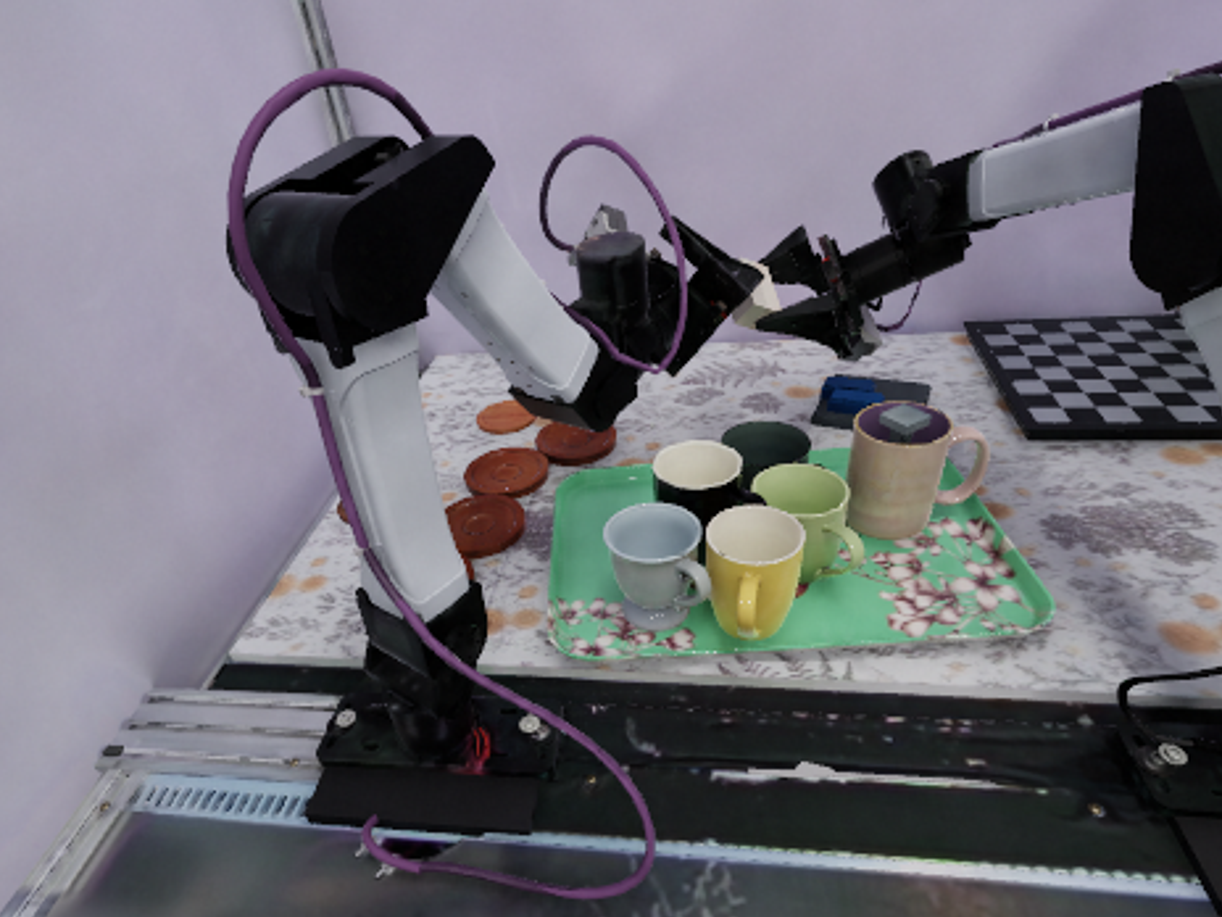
the light blue cup near (667, 565) broader than 4in
Answer in JSON. Answer: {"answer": false}
What is the longest dimension of the light blue cup near (667, 565)? Answer in inches. Answer in JSON. Answer: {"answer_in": 4.7}
Please compute the straight-line distance between the light blue cup near (667, 565) and the yellow cup near (751, 552). Answer in inches. Answer in JSON. Answer: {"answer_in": 4.0}
which one is more distant the yellow cup near (751, 552) or the brown coaster near (470, 530)
Answer in JSON. Answer: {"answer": "brown coaster"}
